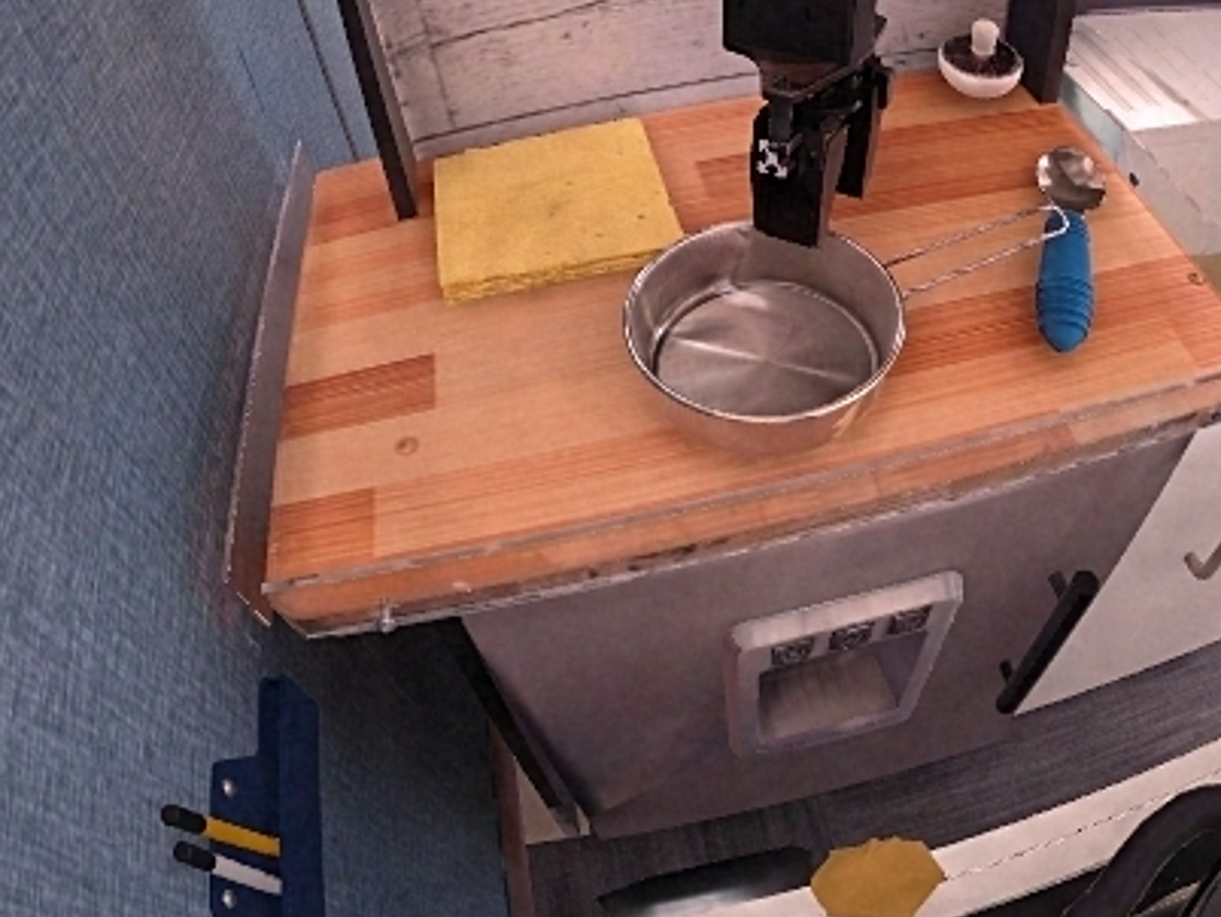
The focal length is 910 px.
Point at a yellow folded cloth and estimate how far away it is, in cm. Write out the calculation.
Position in the image: (578, 223)
Edges: (437, 233), (665, 186)
Apparent size = sqrt((665 - 437)**2 + (233 - 186)**2) = 233 px
True size ~ 10.5 cm
Depth = focal length * true size / apparent size = 910 * 10.5 / 233 = 41.0 cm
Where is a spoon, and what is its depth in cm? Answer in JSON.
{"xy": [1055, 283], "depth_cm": 33.2}
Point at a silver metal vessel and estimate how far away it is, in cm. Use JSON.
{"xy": [797, 332], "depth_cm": 34.7}
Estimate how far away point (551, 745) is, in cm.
48.4
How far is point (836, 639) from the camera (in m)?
0.404
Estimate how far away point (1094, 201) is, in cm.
37.0
